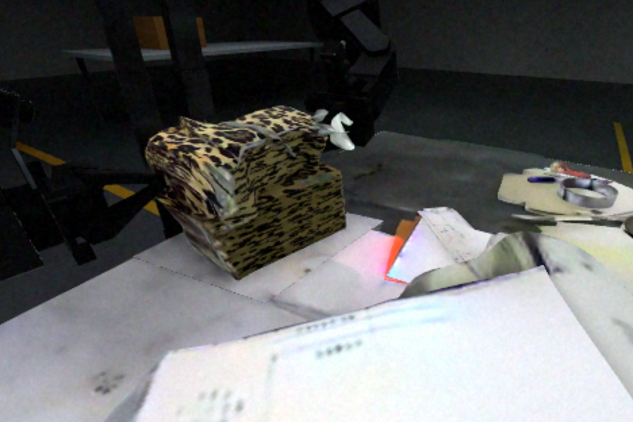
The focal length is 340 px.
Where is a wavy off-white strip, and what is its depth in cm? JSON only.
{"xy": [578, 217], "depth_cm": 51.4}
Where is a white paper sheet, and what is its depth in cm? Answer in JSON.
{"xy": [286, 271], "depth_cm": 41.1}
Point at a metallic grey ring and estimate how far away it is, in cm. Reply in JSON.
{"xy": [579, 198], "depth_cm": 54.0}
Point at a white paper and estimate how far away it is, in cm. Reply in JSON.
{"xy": [456, 217], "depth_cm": 52.6}
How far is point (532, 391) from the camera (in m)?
0.13
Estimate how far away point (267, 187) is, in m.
0.40
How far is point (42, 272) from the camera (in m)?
1.57
